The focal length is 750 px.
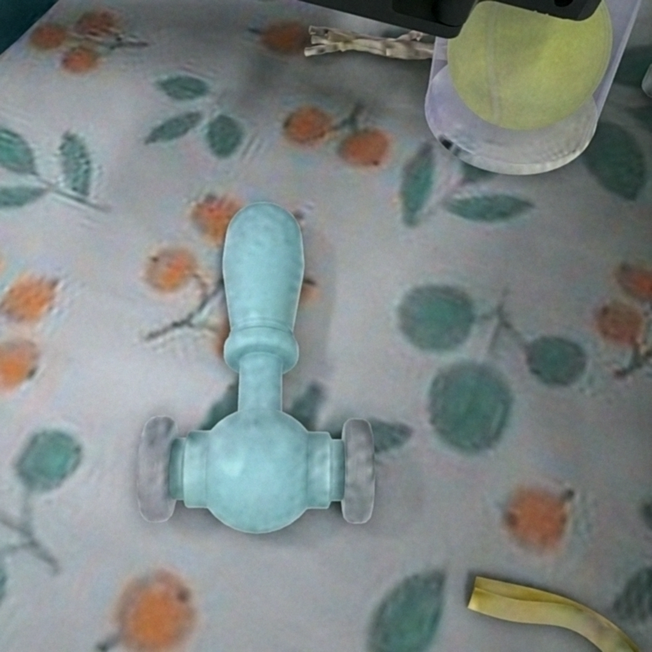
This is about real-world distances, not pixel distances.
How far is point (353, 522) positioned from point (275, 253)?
0.320 ft

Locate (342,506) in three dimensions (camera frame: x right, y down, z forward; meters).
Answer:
(0.005, 0.057, 0.237)

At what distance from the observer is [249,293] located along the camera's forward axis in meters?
0.26

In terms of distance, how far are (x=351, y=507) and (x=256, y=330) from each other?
0.07 m

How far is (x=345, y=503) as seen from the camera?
227mm

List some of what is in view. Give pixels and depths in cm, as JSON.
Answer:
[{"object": "yellow tape measure", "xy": [526, 598], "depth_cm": 23.2}, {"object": "beige knotted rope", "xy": [351, 38], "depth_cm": 36.8}]

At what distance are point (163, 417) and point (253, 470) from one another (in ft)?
0.12

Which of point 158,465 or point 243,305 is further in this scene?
point 243,305

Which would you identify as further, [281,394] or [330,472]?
[281,394]

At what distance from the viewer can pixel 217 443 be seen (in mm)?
225

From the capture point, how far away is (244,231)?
0.894 ft

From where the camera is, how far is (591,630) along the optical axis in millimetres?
228

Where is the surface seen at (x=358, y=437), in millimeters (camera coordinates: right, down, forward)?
(10, 34, 228)

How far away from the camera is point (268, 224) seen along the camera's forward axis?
0.897 feet

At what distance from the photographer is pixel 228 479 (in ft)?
0.72

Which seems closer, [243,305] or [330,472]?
[330,472]

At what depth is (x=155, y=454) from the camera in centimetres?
22.1

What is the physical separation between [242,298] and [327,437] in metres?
0.06
